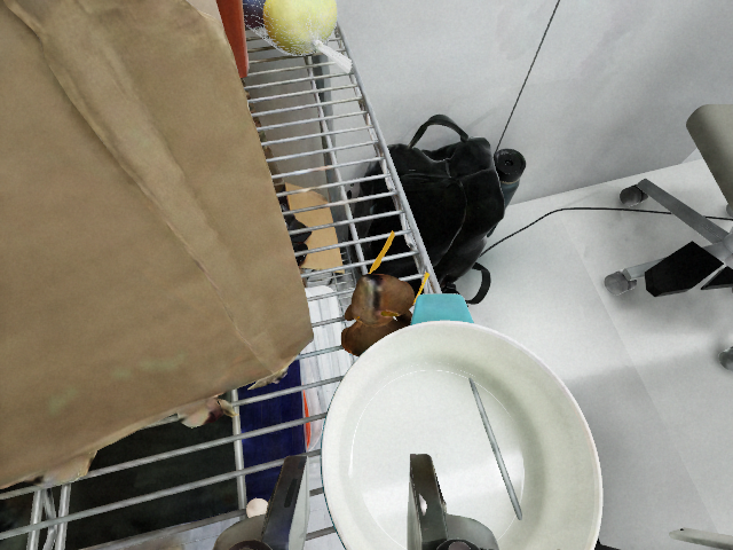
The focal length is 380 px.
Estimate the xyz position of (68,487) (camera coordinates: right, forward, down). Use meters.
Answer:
(-0.189, 0.243, 0.135)

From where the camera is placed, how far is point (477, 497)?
8.45 inches

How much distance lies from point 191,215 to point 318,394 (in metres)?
0.551

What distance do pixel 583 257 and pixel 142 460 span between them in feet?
3.991

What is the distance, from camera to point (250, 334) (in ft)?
0.656

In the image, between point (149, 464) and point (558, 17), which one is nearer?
point (149, 464)

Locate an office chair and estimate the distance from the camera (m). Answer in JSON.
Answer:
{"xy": [684, 276], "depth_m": 0.945}

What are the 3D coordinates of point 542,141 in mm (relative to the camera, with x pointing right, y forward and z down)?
(456, 994, -346)

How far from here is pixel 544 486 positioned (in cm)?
21.0

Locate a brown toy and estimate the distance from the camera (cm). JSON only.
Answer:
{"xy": [383, 306], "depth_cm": 23.6}

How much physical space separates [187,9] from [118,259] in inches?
3.43

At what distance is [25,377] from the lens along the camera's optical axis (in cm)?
16.7

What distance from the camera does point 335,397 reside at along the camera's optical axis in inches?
7.24

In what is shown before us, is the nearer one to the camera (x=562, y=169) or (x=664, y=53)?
(x=664, y=53)

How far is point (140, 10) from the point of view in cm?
9.5

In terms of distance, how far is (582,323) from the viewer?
3.434ft

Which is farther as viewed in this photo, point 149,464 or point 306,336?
point 149,464

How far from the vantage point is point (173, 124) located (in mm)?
114

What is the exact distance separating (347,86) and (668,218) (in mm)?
1282
